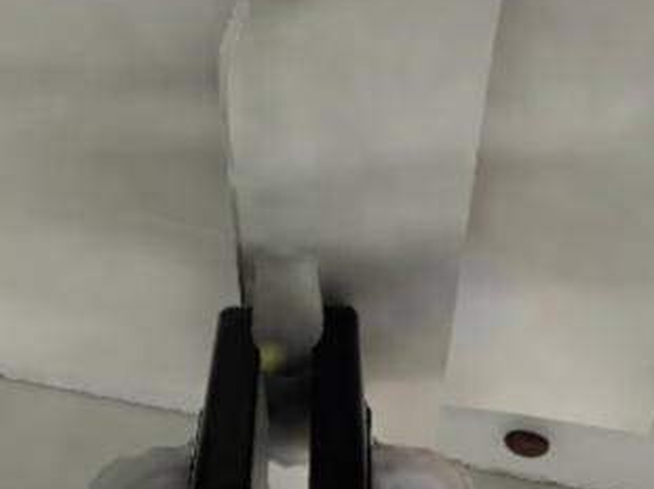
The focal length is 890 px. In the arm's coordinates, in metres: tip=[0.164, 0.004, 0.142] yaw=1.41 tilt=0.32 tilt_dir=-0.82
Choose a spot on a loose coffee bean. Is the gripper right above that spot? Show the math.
Loose coffee bean: at (522, 441)
Spot straight below the gripper: (345, 170)
Offset right in the image: about 0.043 m
Offset up in the image: about -0.073 m
Image right, in the arm's axes = (cos(yaw), sin(yaw)) = (cos(1.41), sin(1.41)) = (0.160, 0.987)
Image up, in the arm's axes = (-sin(yaw), cos(yaw)) = (-0.987, 0.160)
Move = offset right * image right + offset up * image up = 0.043 * (0.160, 0.987) + (-0.073) * (-0.987, 0.160) = (0.079, 0.031) m
Goal = tip + move = (0.164, 0.004) + (0.079, 0.031) = (0.243, 0.035) m
Distance to move = sqrt(0.079^2 + 0.031^2) = 0.085 m
Lined up (within 0.02 m)? 0.085 >= 0.02, so no
